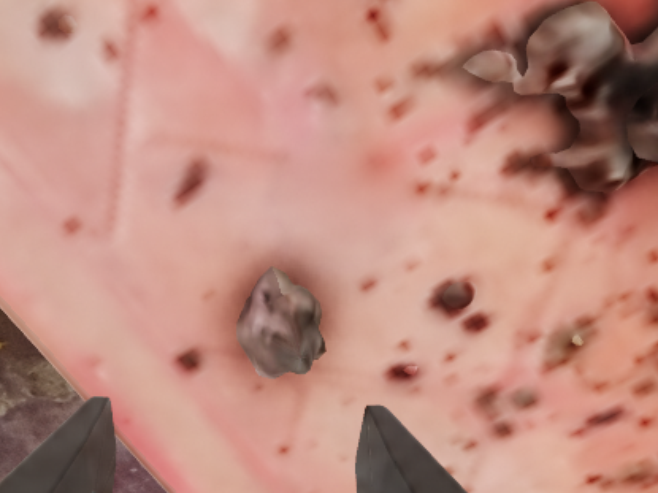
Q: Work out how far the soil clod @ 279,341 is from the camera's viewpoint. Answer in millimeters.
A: It's 135 mm away.
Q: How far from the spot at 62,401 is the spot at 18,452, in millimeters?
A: I get 134 mm.
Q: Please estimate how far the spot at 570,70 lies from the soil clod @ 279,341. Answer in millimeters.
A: Around 73 mm.
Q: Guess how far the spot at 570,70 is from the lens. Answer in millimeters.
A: It's roughly 132 mm from the lens.
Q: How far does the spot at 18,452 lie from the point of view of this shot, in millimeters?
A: Roughly 979 mm.
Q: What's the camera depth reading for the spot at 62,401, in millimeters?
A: About 948 mm.
